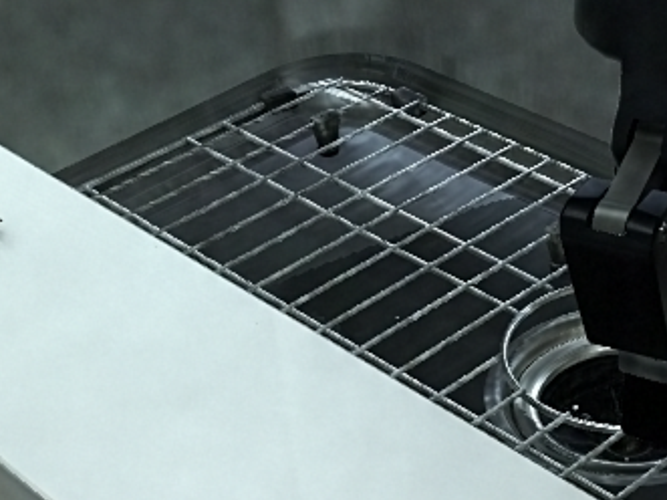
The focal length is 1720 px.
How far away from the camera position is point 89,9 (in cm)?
96.8

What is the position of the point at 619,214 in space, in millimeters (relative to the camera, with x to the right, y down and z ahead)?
(75, -9, 450)

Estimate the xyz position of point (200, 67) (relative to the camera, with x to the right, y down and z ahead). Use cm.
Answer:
(-7.9, -10.9, 103.0)

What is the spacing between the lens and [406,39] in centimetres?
105.2

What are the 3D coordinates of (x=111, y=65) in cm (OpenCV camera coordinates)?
(-12.7, -10.5, 98.9)

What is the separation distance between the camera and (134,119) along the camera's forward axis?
1009 mm

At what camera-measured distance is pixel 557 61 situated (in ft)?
3.15

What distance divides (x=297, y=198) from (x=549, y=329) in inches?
6.53

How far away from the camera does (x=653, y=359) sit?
50.1 centimetres

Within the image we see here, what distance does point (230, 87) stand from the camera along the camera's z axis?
3.444ft

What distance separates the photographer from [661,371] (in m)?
0.50

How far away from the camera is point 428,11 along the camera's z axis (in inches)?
40.44

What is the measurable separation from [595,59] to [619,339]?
0.47 meters

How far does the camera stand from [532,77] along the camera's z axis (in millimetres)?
979
